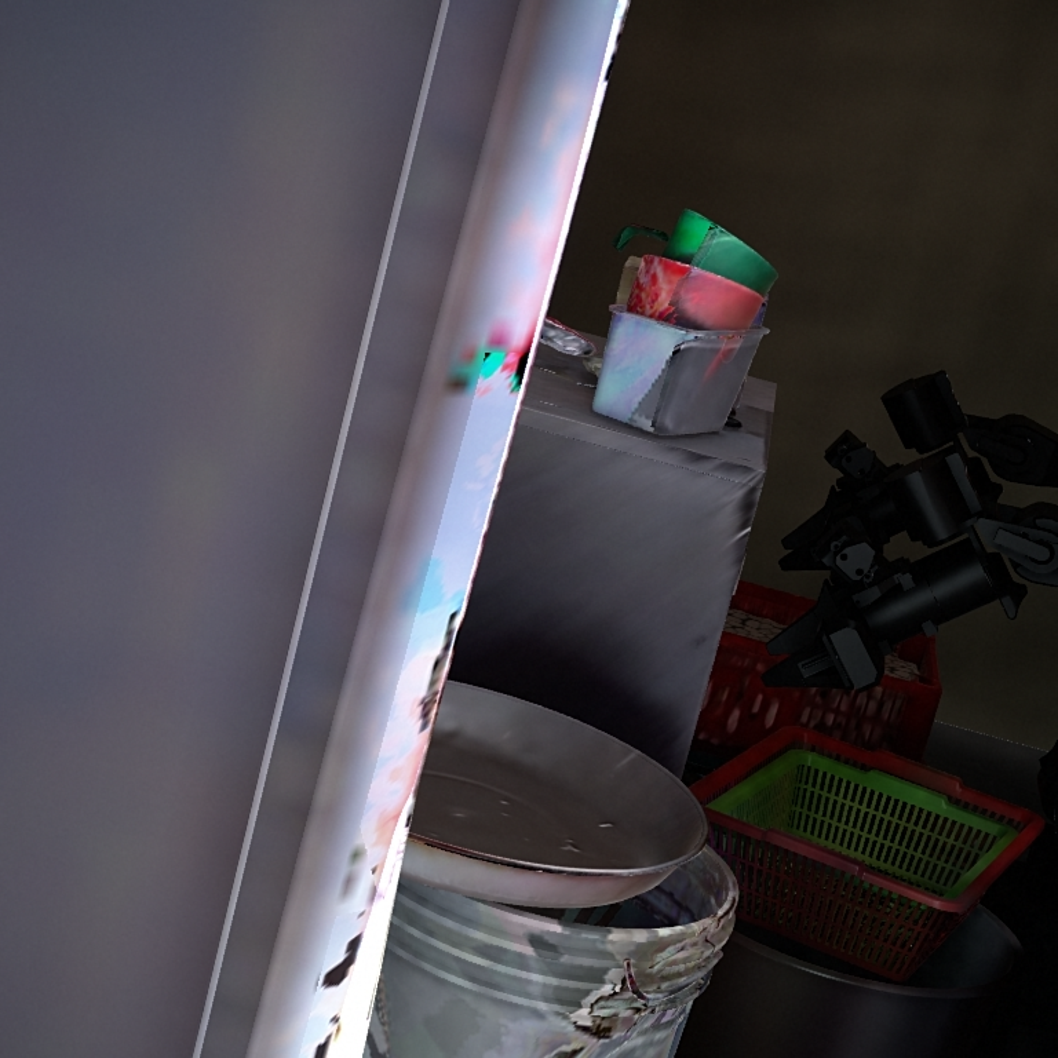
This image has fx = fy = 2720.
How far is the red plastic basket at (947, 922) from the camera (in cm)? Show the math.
Actual size ≈ 27.2 cm
Edge pixels: (692, 785), (980, 900)
Size in pixels = √((980 − 692)² + (900 − 785)²) = 310 px
Distance = focal length × actual size / size in pixels = 2720 × 27.2 / 310 = 238.7 cm
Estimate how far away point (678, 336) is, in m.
2.209
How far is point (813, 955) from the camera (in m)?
2.655
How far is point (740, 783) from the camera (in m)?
2.488
